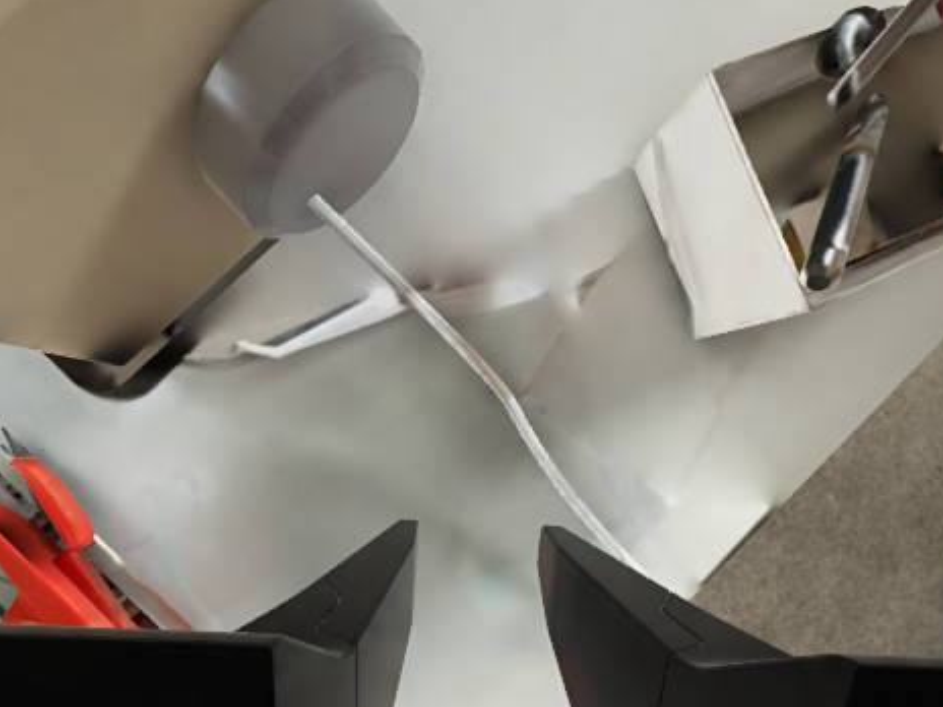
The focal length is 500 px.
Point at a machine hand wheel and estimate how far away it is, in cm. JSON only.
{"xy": [277, 114], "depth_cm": 10.9}
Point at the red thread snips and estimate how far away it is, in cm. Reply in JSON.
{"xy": [64, 580], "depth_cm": 18.0}
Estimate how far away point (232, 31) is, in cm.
11.3
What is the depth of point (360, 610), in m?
0.065
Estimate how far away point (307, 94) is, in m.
0.110
